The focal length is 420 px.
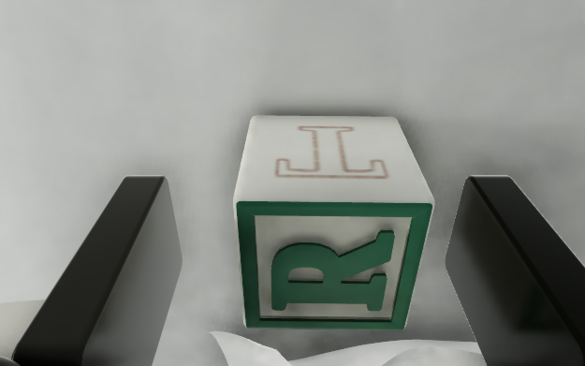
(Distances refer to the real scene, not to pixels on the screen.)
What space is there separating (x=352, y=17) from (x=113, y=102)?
5.0 cm

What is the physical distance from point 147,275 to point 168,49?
0.043 meters

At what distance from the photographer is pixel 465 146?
0.091m

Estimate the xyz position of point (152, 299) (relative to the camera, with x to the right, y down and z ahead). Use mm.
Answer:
(-22, 18, 66)

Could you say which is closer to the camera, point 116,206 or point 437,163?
point 116,206

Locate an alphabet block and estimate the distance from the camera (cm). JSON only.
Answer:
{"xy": [328, 260], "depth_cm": 6.8}

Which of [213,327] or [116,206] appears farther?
[213,327]

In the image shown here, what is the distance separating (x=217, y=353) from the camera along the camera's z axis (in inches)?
5.19

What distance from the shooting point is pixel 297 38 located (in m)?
0.079

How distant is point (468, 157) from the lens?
9.3 cm

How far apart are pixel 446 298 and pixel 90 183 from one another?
3.82 inches

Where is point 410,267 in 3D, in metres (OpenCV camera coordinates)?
(0.019, 0.014, 0.069)

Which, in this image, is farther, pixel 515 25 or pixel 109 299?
pixel 515 25

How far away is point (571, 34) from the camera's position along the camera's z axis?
7.8 cm

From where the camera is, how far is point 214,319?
123mm

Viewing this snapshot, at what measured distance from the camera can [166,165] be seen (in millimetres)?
94

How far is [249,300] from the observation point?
0.073 meters

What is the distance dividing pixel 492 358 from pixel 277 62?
0.063 m
